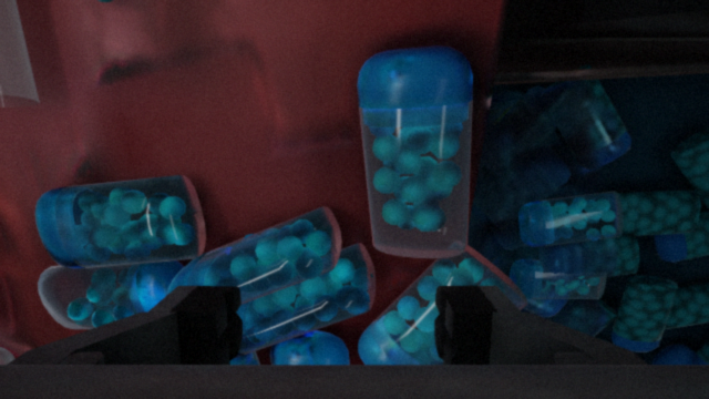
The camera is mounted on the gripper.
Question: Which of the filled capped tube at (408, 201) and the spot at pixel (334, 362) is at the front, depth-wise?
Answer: The filled capped tube at (408, 201) is closer.

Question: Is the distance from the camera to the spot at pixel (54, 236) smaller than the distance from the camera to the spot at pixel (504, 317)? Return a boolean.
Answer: false

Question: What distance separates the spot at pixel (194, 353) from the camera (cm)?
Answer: Close to 8.2cm.

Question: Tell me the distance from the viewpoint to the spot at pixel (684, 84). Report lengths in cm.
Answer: The depth is 27.8cm.

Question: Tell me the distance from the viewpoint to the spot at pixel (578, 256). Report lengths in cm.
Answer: That's 29.8cm.

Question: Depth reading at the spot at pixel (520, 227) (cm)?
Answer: About 30.3cm.

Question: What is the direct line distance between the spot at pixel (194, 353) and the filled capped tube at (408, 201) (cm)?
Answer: Approximately 7.7cm.

